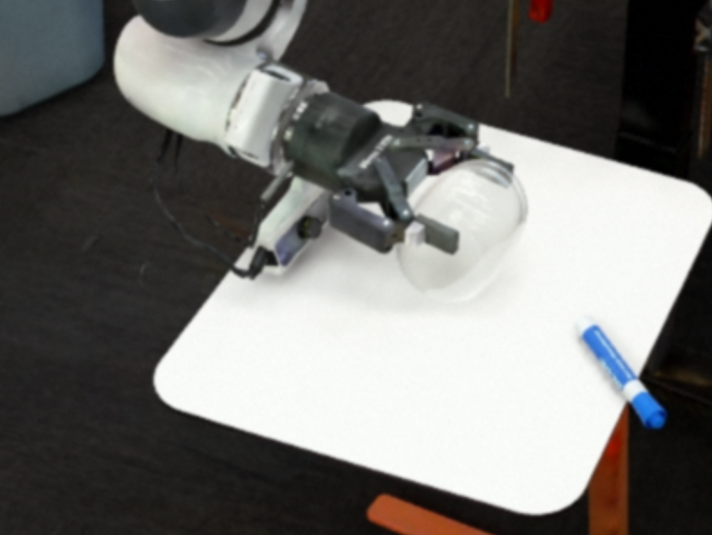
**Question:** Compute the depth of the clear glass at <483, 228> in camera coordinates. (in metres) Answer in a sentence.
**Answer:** Measured from the camera, the clear glass at <483, 228> is 1.27 m away.

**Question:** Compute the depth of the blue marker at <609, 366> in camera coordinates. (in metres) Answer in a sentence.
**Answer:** Measured from the camera, the blue marker at <609, 366> is 1.28 m away.

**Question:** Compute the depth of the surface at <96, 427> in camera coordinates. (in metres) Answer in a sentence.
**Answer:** Measured from the camera, the surface at <96, 427> is 2.12 m away.

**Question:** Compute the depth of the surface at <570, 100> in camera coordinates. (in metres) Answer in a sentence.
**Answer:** Measured from the camera, the surface at <570, 100> is 2.56 m away.

